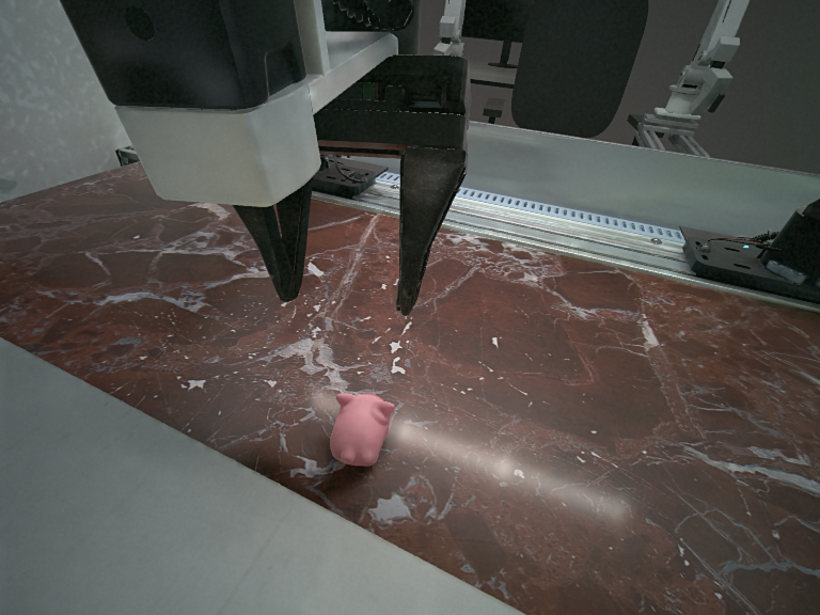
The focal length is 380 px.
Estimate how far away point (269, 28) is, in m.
0.072
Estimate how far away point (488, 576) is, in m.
0.181
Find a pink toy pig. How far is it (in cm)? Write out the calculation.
Pixel: (356, 412)
Endpoints: (356, 465), (366, 394)
Span in the image = √((366 - 356)² + (465 - 394)²) = 72 px
Real span ≈ 4.0 cm
Distance from the camera = focal length × real span / span in the image = 380 × 4.0 / 72 = 21.1 cm
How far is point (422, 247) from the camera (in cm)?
15.8
